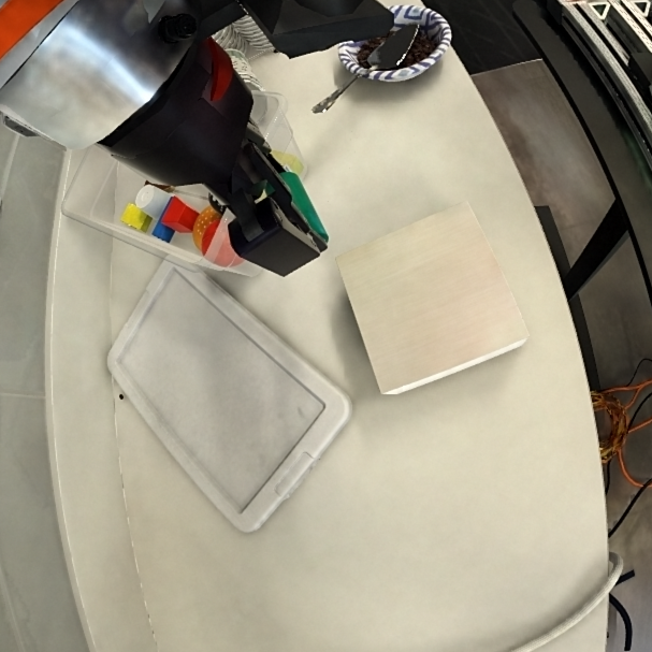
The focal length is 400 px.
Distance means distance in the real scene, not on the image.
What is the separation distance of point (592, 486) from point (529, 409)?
4.03 inches

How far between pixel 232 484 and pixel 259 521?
0.174 ft

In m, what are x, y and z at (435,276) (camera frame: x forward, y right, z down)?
(0.330, 0.093, -0.041)

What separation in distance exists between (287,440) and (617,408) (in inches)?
41.46

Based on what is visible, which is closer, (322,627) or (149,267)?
(322,627)

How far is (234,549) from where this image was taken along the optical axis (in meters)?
0.421

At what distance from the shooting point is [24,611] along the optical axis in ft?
0.967

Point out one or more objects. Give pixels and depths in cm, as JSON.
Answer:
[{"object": "toy red block", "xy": [183, 214], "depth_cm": 48.0}, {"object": "wooden box", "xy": [440, 308], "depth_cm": 32.4}, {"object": "metal cake server", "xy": [395, 44], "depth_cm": 42.6}, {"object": "white translucent bin lid", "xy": [243, 380], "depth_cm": 44.4}]

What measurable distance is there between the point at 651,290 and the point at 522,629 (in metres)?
0.363

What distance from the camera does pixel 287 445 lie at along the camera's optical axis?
1.352ft

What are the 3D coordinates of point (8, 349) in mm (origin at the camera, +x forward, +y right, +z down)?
(393, -396, 33)

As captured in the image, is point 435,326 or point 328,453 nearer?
point 435,326

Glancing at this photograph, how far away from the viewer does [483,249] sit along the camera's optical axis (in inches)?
12.52

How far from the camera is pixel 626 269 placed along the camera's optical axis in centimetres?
102.3

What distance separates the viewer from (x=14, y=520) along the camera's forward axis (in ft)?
1.104

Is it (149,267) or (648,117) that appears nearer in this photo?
(648,117)

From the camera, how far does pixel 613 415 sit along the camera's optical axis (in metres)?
0.950

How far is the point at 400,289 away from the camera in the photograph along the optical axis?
1.114 ft
